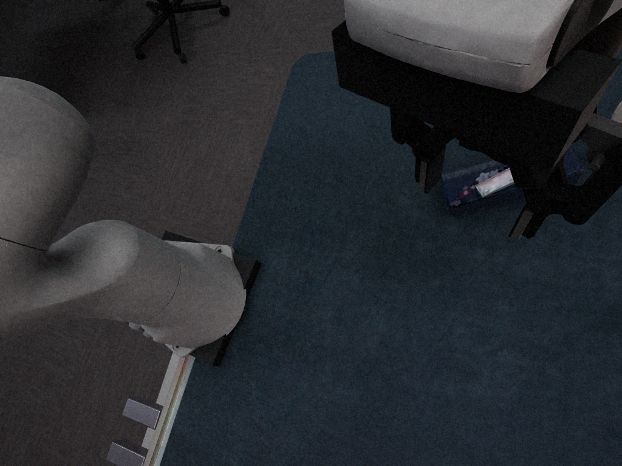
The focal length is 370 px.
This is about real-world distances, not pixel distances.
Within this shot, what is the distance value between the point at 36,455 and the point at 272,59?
2.048 m

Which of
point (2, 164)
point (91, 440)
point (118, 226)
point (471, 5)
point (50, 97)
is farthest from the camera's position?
point (91, 440)

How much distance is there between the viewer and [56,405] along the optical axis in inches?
61.10

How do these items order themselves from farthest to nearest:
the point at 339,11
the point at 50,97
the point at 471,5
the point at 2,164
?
the point at 339,11
the point at 50,97
the point at 2,164
the point at 471,5

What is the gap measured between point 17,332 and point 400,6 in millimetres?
375

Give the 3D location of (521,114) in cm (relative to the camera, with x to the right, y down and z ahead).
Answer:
(6.4, -3.6, 11.1)

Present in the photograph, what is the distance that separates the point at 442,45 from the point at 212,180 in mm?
1687

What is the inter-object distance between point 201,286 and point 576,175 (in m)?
0.504

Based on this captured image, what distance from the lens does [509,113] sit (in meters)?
0.113

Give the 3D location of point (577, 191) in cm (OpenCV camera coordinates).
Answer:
(15.3, -2.4, 21.0)

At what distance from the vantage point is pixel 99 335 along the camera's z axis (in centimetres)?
160.7

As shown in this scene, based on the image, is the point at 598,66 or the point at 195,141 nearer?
the point at 598,66

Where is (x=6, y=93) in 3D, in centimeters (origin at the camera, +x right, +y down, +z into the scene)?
(-23.0, -10.6, 27.6)

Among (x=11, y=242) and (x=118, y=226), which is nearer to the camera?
(x=11, y=242)

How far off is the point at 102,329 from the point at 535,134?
1.854 metres

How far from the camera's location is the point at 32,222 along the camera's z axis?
289mm

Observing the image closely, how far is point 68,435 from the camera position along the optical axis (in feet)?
4.856

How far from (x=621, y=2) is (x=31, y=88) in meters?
0.365

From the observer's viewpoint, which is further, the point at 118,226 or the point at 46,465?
the point at 46,465

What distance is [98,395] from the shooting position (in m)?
1.500

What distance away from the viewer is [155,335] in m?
0.497

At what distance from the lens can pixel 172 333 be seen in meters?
0.499

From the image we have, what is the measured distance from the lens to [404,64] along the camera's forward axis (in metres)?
0.128
